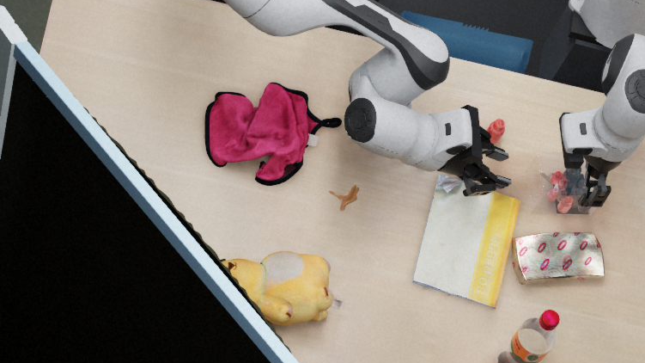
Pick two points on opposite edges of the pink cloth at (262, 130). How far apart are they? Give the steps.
Physical size ≈ 18.7 cm
Opposite edges: (214, 95), (303, 160)
Size in pixels = √((303 - 214)² + (160 - 95)²) = 110 px
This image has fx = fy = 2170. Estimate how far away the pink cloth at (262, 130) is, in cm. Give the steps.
Depth = focal length · physical size / size in pixels = 2170 · 18.7 / 110 = 368.9 cm
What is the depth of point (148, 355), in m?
2.712
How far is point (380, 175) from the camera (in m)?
3.695
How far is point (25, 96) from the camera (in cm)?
248.6
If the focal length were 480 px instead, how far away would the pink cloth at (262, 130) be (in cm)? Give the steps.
Depth = focal length · physical size / size in pixels = 480 · 18.7 / 110 = 81.6 cm
